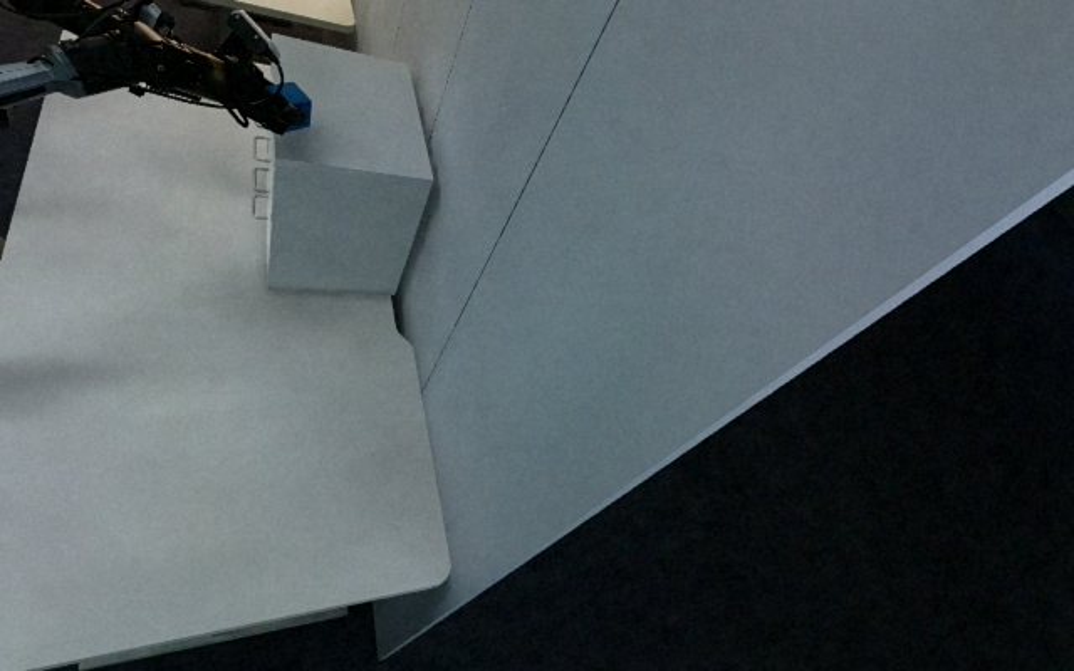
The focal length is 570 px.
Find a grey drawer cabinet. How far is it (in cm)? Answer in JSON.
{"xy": [349, 146], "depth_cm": 98.9}
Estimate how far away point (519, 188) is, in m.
0.764
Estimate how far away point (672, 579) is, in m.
2.003
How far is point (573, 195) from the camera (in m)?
0.639
